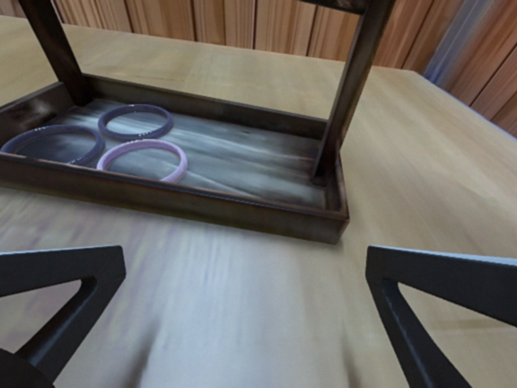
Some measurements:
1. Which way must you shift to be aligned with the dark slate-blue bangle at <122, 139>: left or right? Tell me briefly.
Easy: left.
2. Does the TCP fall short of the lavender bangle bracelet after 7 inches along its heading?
no
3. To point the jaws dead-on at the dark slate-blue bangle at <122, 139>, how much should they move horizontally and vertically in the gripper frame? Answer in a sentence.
Go 5.3 inches left and 2.0 inches up.
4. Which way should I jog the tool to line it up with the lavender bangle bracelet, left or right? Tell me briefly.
The lavender bangle bracelet? left.
